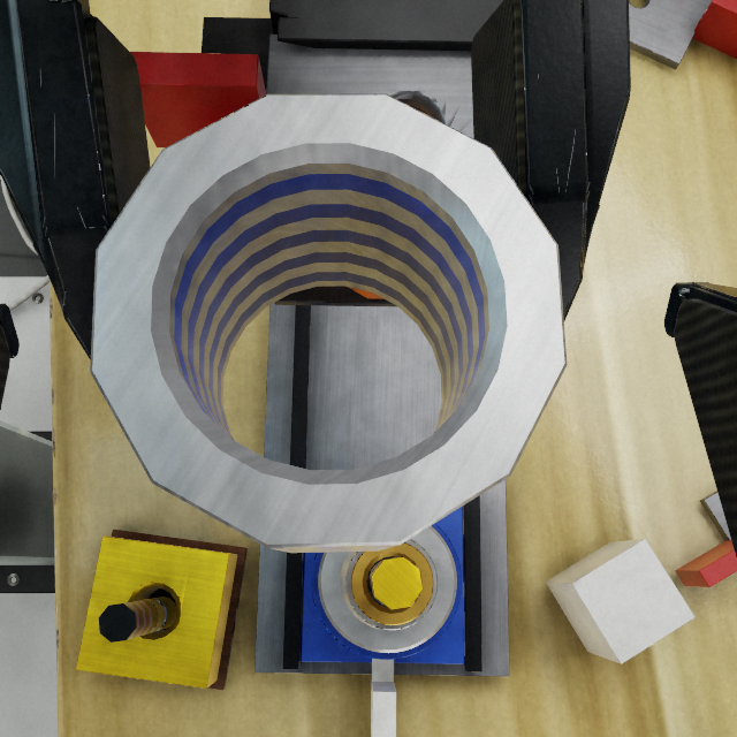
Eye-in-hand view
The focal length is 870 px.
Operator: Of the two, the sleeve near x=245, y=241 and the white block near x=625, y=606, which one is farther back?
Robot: The white block.
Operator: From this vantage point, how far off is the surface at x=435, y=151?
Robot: 89 mm.
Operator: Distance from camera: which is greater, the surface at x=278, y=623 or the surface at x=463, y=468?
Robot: The surface at x=278, y=623.
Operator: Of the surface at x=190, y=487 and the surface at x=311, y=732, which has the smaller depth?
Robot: The surface at x=190, y=487.
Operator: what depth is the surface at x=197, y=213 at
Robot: 88 mm.
